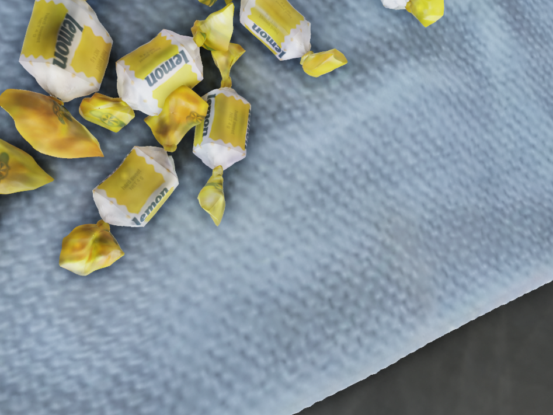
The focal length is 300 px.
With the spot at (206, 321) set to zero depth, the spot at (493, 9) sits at 4 centimeters.
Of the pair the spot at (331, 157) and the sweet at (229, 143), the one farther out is the spot at (331, 157).
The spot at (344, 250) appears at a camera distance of 11 centimeters.
